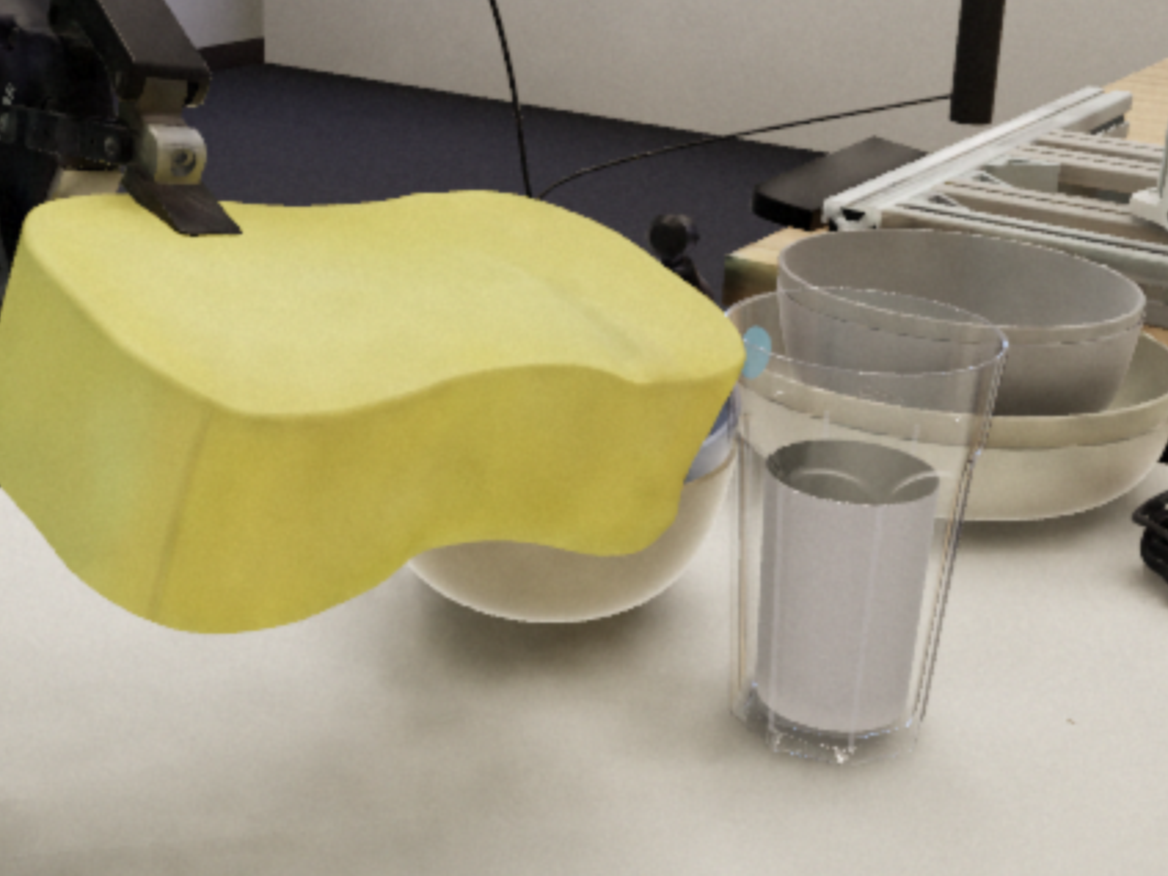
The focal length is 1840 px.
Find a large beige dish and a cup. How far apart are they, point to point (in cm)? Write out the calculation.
Large beige dish: pixel (1006, 488), depth ≈ 79.8 cm
Cup: pixel (855, 497), depth ≈ 59.5 cm
Difference across the image ≈ 10.9 cm
Depth difference = 79.8 − 59.5 = 20.3 cm
Distance = √(difference across the image² + depth difference²) = √(10.9² + 20.3²) = 23.0 cm
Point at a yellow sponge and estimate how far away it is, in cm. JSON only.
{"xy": [342, 373], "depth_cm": 46.5}
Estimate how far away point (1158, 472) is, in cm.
89.9
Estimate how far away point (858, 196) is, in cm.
111.0
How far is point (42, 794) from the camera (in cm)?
59.7
